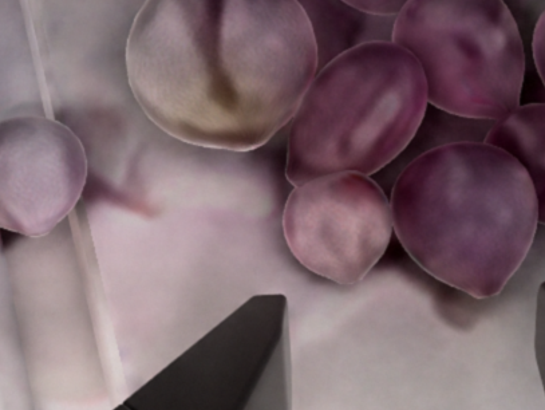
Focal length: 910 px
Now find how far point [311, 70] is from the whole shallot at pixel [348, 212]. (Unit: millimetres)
27 mm
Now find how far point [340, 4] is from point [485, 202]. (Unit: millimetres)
62 mm
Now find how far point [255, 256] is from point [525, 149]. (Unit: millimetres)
53 mm
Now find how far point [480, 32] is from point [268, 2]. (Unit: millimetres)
38 mm
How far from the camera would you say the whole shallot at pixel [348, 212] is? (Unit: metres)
0.16 m
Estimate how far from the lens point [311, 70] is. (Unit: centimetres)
16 cm
